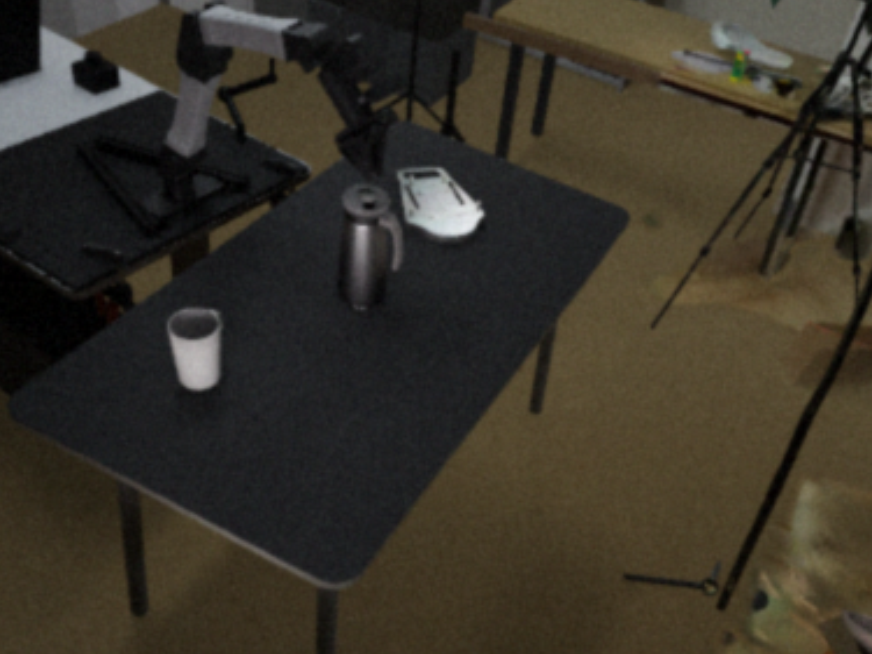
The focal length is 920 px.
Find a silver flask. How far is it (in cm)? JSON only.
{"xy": [370, 287], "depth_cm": 182.7}
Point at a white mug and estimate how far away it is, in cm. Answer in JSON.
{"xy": [196, 352], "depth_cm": 155.8}
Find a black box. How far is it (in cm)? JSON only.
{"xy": [87, 73], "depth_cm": 226.0}
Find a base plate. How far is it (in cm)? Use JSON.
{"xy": [461, 217], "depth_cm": 211.5}
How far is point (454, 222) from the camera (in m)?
2.097
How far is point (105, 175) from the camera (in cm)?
198.4
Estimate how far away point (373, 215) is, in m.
1.710
